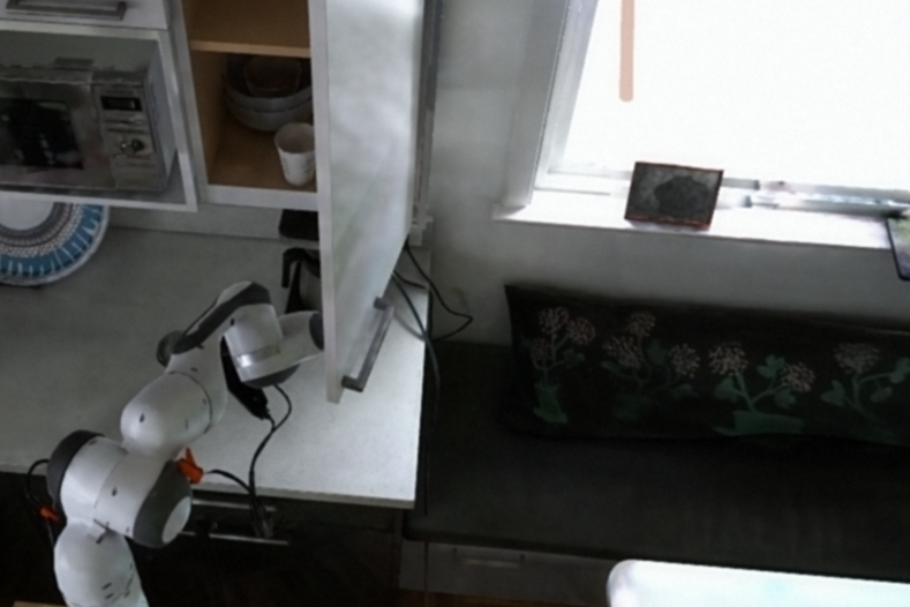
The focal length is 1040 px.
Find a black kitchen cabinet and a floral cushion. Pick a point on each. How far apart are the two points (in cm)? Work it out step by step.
Black kitchen cabinet: pixel (262, 576), depth ≈ 245.4 cm
Floral cushion: pixel (746, 356), depth ≈ 245.3 cm
Offset in the image plane ≈ 125.3 cm
Depth offset = 245.4 − 245.3 = 0.1 cm
Total distance = √(offset in the image plane² + depth offset²) = √(125.3² + 0.1²) = 125.3 cm
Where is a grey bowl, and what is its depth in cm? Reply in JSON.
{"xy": [291, 114], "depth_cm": 191.3}
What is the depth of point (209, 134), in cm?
184.6
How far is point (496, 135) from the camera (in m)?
2.199
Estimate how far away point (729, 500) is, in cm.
245.8
